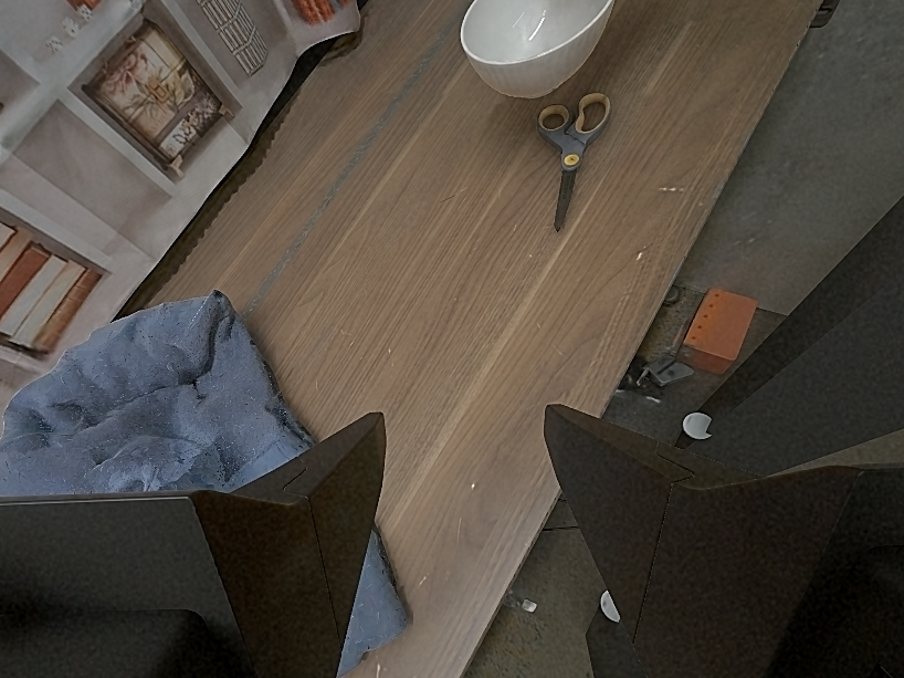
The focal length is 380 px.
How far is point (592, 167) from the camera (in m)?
0.427
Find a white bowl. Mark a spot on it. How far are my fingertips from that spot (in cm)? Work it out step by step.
Where the fingertips would meet: pixel (465, 426), depth ≈ 11.1 cm
White bowl: pixel (522, 54), depth ≈ 40.5 cm
Ahead = object depth - fingertip depth = 40.5 - 11.1 = 29.4 cm
Right of the fingertips ≈ 9.1 cm
Down from the fingertips ≈ -37.3 cm
Total distance = sqrt(ahead^2 + right^2 + down^2) = sqrt(29.4^2 + 9.1^2 + (-37.3)^2) = 48.4 cm
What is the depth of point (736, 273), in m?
1.051
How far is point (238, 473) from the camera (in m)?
0.364
